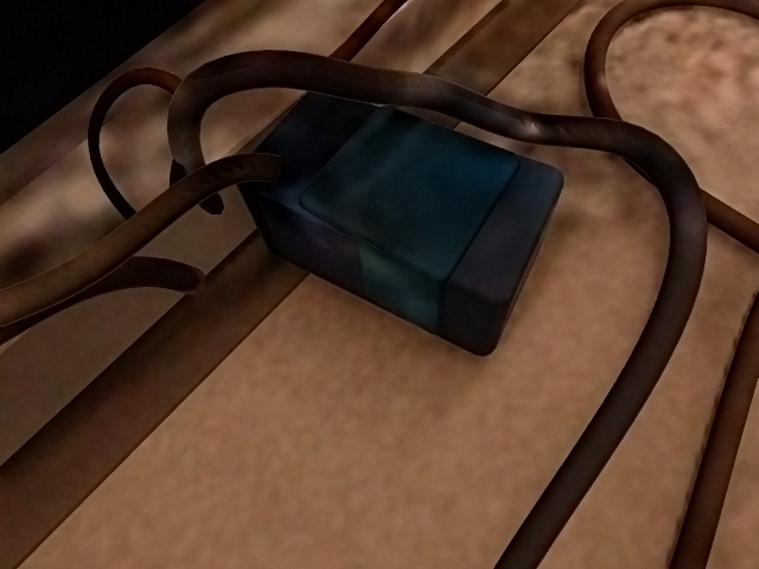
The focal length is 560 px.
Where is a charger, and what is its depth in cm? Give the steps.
Position in the image: (355, 181)
Endpoints: (258, 145), (531, 268)
Apparent size = √((531 − 258)² + (268 − 145)²) = 299 px
Physical size ≈ 14.8 cm
Depth = focal length × physical size / apparent size = 560 × 14.8 / 299 = 27.7 cm
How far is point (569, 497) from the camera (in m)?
0.25
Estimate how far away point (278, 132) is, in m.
0.29
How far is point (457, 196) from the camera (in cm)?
25.8
